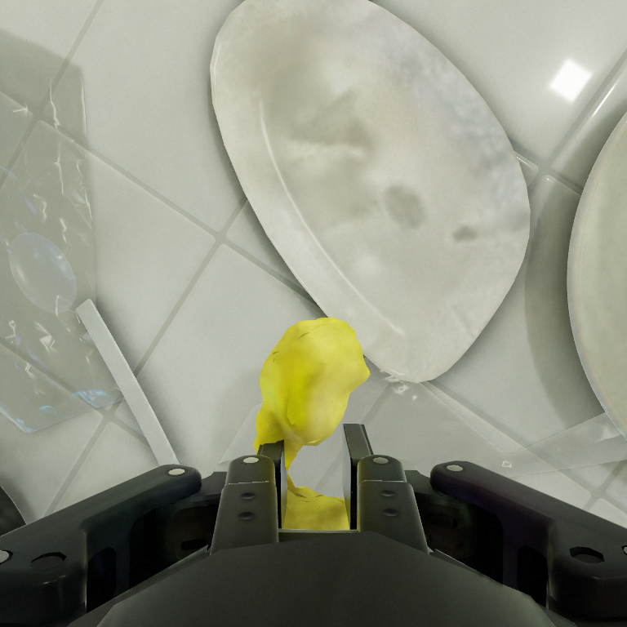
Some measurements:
what in-plane offset gets the end effector aligned with the white utensil in the wrist cam view
Left: 11.2 cm, up: 3.3 cm.
Where is the oval dish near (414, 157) left-right relative to the gripper fingers, and how far?
Right: 4.6 cm.
Teleop question: on the wrist feed, do I drive up or down to aim at the oval dish?
Up.
how far ahead of the gripper tips is the oval dish along its axis
8.6 cm.
Forward distance along the gripper's axis, fingertips to the white utensil?
9.5 cm.
